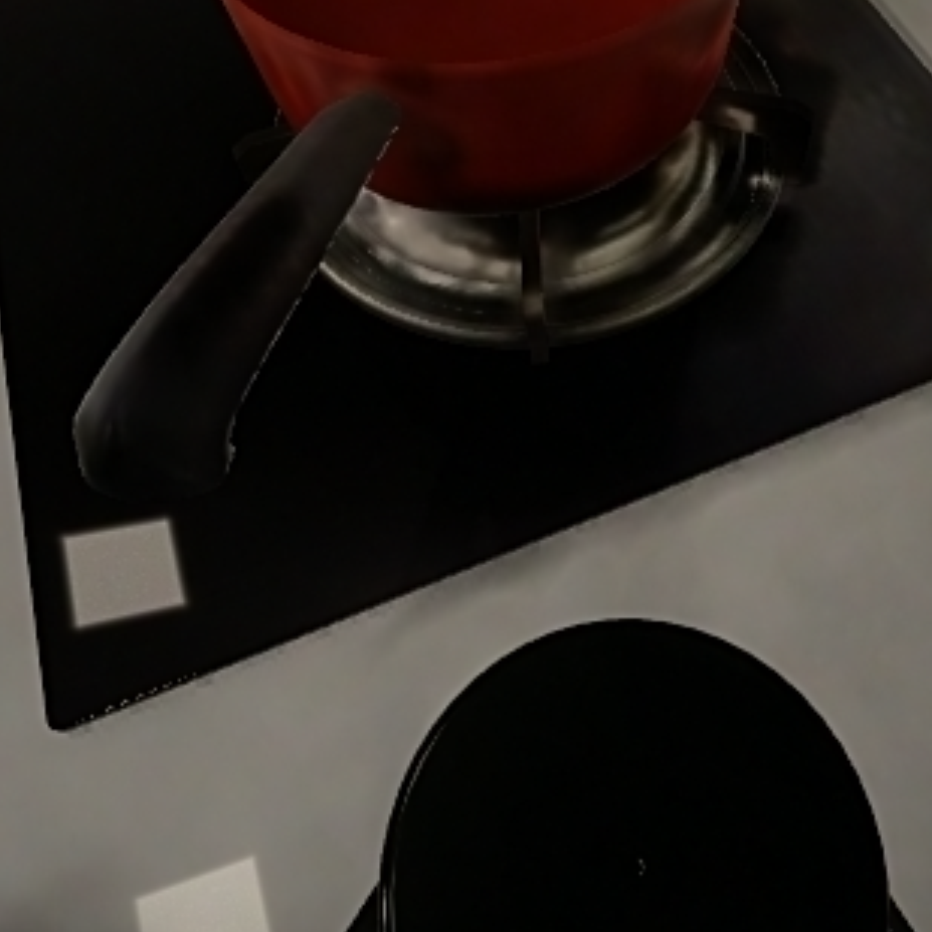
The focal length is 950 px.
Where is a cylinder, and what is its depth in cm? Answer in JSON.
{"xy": [646, 776], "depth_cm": 5.9}
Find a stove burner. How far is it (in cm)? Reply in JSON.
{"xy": [779, 119], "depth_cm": 38.9}
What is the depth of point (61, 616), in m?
0.33
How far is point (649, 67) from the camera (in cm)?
29.5
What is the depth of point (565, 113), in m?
0.29
